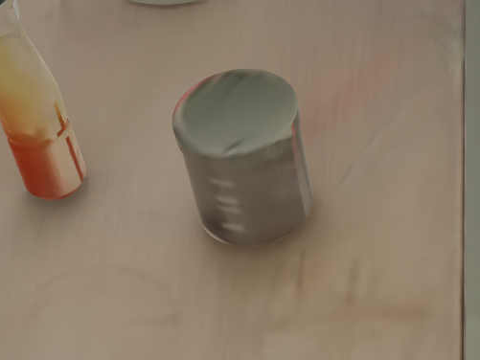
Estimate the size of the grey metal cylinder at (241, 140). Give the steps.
Physical size ≈ 14.4 cm
Edge pixels: (224, 71), (267, 243)
Apparent size = √((267 - 224)² + (243 - 71)²) = 177 px
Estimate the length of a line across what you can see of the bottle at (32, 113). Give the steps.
Physical size ≈ 5.5 cm
Edge pixels: (2, 124), (64, 103)
Apparent size = √((64 - 2)² + (124 - 103)²) = 65 px
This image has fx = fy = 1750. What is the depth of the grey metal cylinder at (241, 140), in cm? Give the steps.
Distance = focal length · physical size / apparent size = 1750 · 14.4 / 177 = 142.4 cm
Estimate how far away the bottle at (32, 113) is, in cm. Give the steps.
Distance = focal length · physical size / apparent size = 1750 · 5.5 / 65 = 148.1 cm
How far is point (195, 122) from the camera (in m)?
1.389
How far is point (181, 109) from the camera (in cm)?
140.2
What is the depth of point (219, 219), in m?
1.417
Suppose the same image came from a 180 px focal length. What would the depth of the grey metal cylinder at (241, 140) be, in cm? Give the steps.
Distance = focal length · physical size / apparent size = 180 · 14.4 / 177 = 14.6 cm
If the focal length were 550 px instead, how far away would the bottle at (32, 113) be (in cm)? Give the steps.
Distance = focal length · physical size / apparent size = 550 · 5.5 / 65 = 46.5 cm
